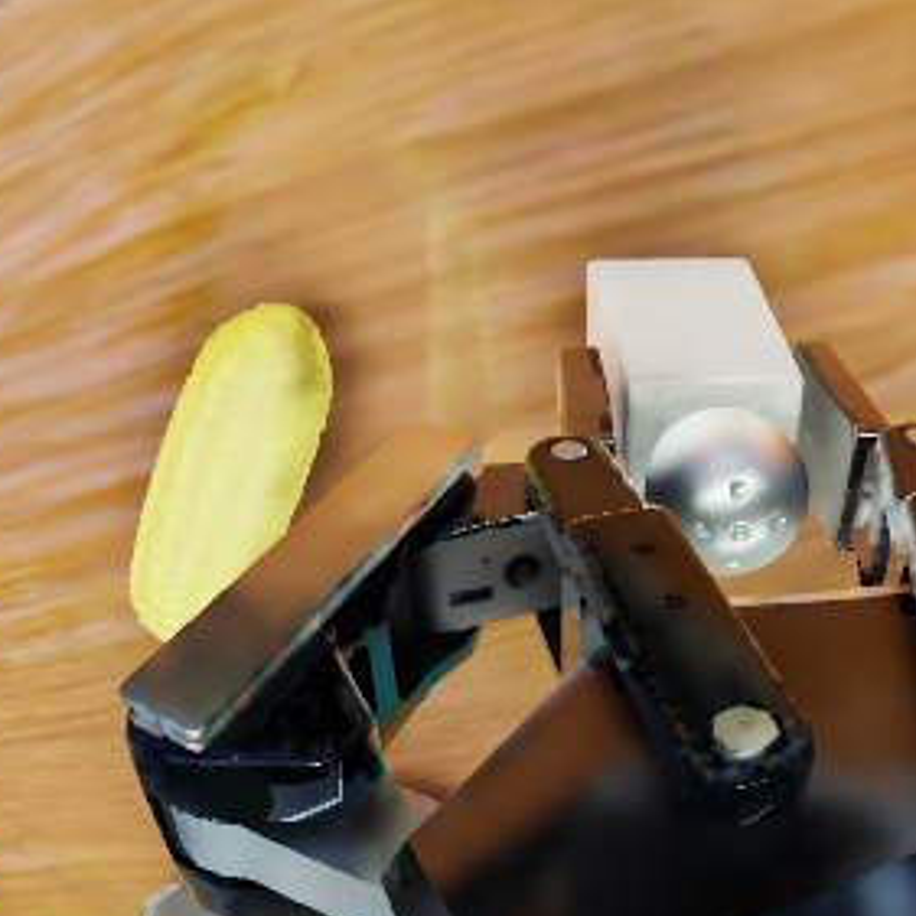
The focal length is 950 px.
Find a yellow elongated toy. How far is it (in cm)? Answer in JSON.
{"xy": [190, 532], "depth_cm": 18.9}
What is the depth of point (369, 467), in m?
0.11
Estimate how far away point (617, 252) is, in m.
0.20
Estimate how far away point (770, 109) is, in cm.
18.6
